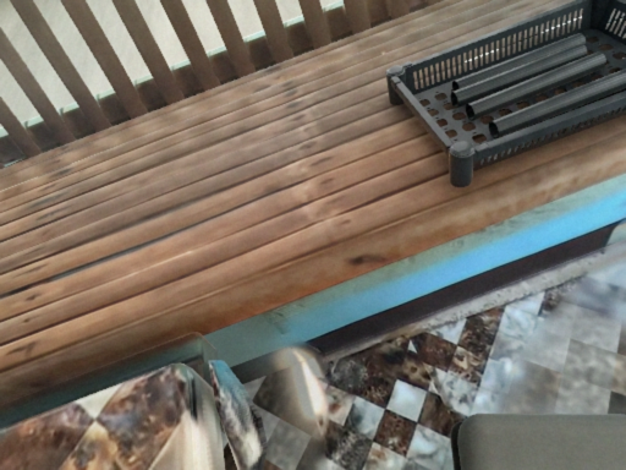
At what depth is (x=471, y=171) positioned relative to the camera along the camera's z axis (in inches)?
14.50

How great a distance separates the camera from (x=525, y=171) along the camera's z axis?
37.8 cm

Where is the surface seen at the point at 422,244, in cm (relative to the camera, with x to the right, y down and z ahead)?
(10.7, 0.9, 40.9)

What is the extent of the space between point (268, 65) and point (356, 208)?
13.01 inches

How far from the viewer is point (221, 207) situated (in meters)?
0.443

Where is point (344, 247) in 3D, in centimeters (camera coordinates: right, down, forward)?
(2.8, 1.2, 37.9)

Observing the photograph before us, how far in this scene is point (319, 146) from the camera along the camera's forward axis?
0.468 metres

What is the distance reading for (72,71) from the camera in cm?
56.3

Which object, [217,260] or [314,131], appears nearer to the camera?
[217,260]

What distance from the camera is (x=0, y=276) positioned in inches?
18.14

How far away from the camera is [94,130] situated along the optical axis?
0.615 m

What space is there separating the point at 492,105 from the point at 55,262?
48.3 cm

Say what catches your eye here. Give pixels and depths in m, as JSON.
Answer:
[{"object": "black rod", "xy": [467, 82], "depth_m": 0.443}, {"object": "black plastic crate", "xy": [402, 75], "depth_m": 0.449}]

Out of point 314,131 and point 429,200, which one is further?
point 314,131

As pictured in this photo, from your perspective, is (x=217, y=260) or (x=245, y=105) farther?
(x=245, y=105)

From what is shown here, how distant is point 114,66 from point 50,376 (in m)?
0.403

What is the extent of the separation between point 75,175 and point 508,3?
0.618 metres

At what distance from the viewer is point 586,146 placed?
1.244 ft
